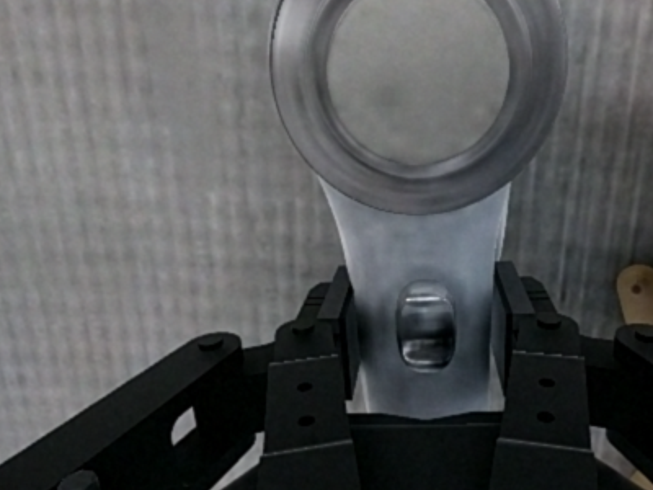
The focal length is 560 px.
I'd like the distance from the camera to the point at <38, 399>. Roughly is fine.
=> Maybe 27 centimeters.
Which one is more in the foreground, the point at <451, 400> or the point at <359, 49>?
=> Going with the point at <359, 49>.
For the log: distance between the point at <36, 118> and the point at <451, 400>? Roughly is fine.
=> Roughly 18 centimeters in a straight line.
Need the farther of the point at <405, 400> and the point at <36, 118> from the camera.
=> It would be the point at <36, 118>.
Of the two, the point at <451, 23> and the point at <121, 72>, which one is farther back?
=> The point at <121, 72> lies farther out.
